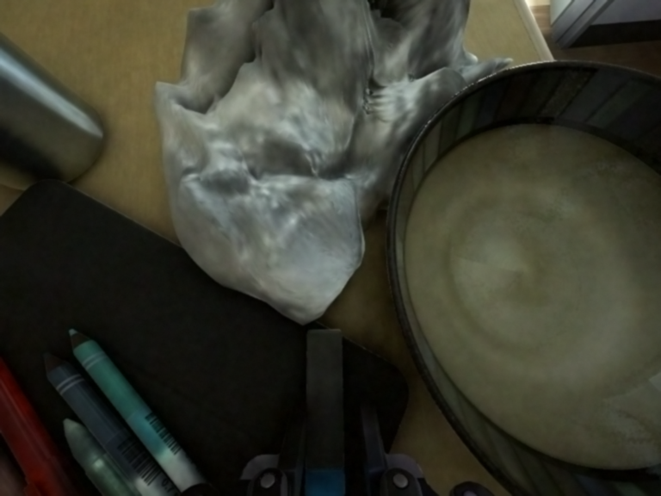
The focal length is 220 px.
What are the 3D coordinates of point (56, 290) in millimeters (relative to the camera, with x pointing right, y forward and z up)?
(-151, 122, -23)

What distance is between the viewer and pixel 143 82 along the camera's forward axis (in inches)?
6.70

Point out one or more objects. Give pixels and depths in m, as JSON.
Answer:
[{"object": "blue-grey white pencil", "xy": [116, 443], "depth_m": 0.102}, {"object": "teal pen", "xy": [176, 463], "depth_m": 0.101}, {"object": "pale green pen", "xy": [85, 449], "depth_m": 0.100}]

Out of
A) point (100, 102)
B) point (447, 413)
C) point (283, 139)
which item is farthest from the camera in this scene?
point (100, 102)

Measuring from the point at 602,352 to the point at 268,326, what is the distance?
18.7 centimetres

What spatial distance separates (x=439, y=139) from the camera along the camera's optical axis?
0.112 meters

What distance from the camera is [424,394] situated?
0.422 feet

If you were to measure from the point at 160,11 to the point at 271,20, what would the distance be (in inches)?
7.51

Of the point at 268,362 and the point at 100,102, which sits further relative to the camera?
the point at 100,102

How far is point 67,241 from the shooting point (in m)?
0.129

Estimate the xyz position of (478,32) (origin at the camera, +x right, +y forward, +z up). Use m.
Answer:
(0.129, 0.194, 0.188)

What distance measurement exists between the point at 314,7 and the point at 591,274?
0.210m

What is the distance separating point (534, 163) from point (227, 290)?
0.670ft

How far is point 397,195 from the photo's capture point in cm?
9.0

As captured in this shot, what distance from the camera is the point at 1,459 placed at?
102 millimetres

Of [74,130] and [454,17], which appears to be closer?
[454,17]

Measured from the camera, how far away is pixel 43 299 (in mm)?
121

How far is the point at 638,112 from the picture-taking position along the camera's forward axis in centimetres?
11.8
